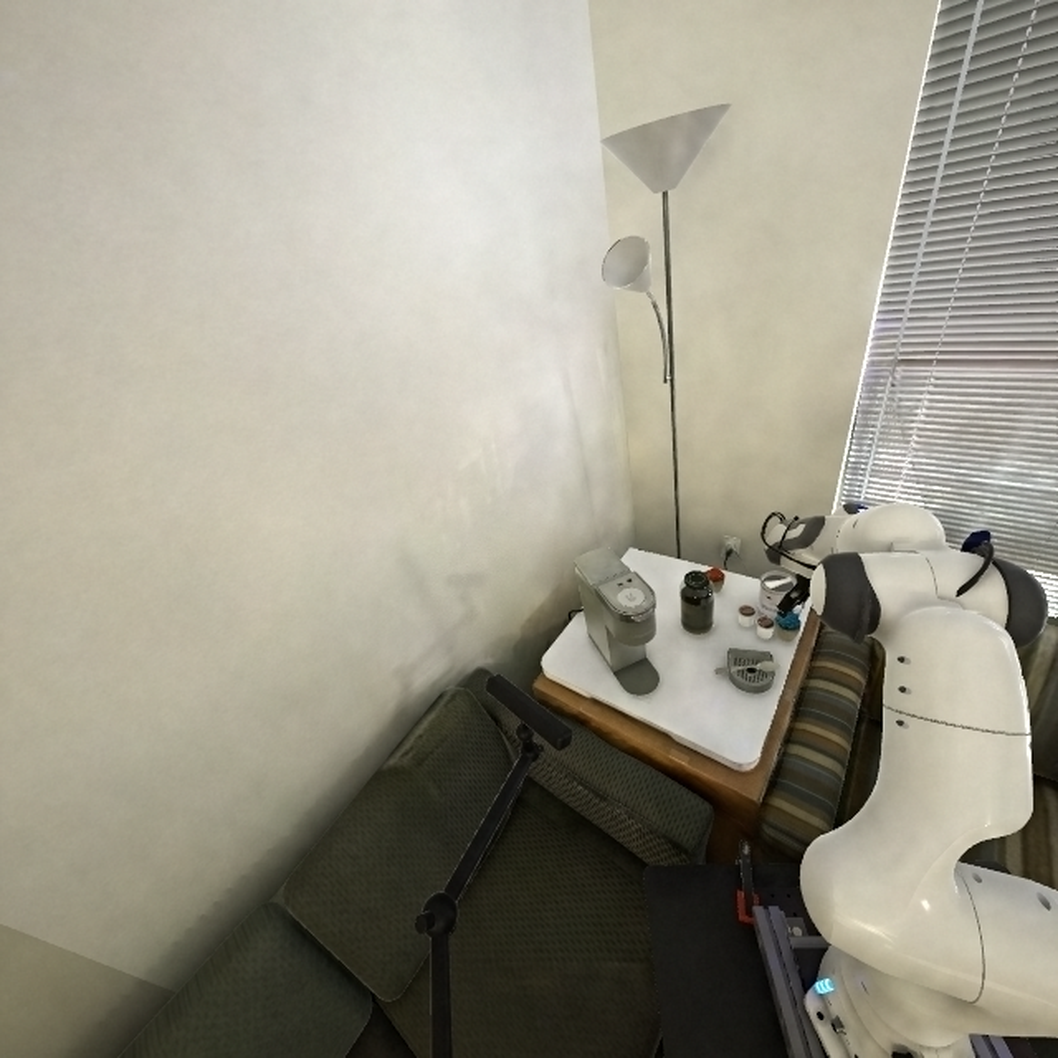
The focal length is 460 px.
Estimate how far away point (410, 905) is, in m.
1.00
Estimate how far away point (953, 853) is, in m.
0.41
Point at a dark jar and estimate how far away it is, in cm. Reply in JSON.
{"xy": [698, 610], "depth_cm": 126.4}
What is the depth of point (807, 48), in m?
1.04
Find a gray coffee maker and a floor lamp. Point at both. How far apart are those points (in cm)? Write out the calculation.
Gray coffee maker: pixel (619, 604), depth ~ 106.2 cm
Floor lamp: pixel (660, 169), depth ~ 100.8 cm
Gap across the image ~ 96.2 cm
Depth gap = 106.2 - 100.8 = 5.4 cm
Straight-line distance = sqrt(gap across the image**2 + depth gap**2) = sqrt(96.2**2 + 5.4**2) = 96.4 cm
